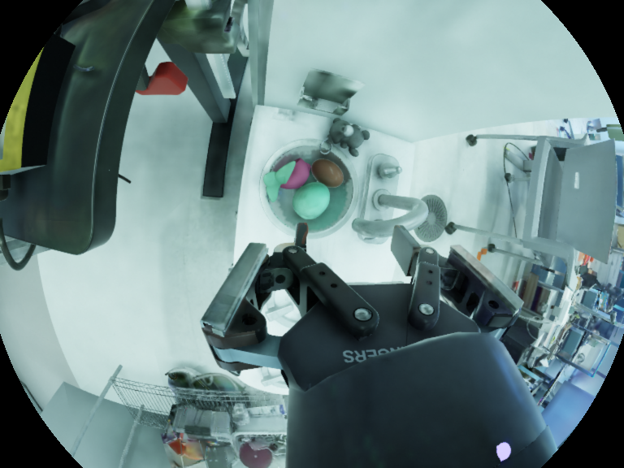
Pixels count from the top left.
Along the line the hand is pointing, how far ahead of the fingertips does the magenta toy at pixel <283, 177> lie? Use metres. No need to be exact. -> 0.19 m.
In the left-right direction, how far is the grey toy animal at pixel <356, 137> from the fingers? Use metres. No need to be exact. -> Right: 0.04 m.
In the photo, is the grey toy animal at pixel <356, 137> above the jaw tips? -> Yes.
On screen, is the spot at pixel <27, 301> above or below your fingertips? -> Below.
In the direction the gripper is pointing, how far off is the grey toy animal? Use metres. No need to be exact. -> 0.20 m.
